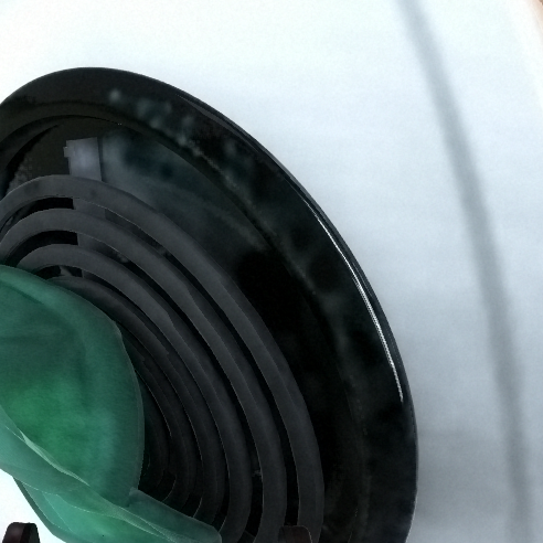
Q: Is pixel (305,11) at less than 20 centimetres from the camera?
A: Yes.
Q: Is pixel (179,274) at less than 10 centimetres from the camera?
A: No.
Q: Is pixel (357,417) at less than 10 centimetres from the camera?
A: No.
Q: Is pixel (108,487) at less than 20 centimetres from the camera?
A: Yes.
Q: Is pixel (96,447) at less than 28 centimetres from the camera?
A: Yes.
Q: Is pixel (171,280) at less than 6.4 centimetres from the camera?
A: No.
